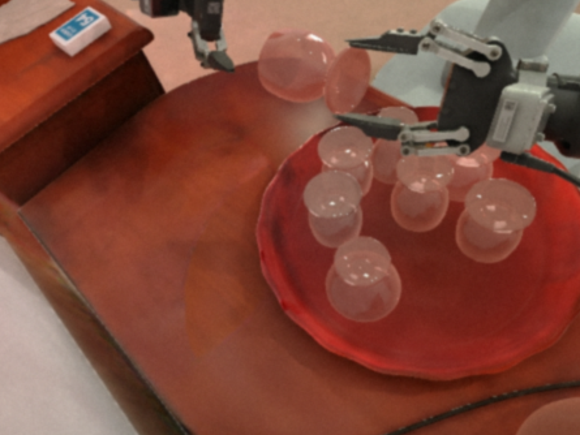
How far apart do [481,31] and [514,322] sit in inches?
33.83

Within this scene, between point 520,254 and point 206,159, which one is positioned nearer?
point 520,254

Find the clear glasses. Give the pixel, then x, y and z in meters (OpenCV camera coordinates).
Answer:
(372, 293), at (0.087, 0.082, 0.500)

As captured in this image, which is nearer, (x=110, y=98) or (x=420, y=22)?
(x=110, y=98)

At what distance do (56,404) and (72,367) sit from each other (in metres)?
0.12

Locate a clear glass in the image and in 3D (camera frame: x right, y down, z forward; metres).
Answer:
(314, 61), at (0.021, -0.136, 0.398)

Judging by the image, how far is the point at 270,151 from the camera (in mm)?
679

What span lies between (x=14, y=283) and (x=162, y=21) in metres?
1.79

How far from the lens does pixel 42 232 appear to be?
666 millimetres

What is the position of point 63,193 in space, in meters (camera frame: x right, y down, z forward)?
(-0.367, -0.039, 0.700)

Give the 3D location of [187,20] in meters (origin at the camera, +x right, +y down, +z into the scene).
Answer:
(-0.480, -0.916, 2.054)

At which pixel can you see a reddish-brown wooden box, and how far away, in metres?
[29, 106], 0.606 metres

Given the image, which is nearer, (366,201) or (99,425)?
(99,425)

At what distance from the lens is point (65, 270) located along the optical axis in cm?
62.5

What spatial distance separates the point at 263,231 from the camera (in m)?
0.57

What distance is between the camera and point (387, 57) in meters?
1.70

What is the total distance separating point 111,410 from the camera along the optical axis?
0.56m

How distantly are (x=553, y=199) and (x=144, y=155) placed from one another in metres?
0.57

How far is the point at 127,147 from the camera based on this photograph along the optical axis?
73.1 centimetres

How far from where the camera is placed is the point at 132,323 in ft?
1.86
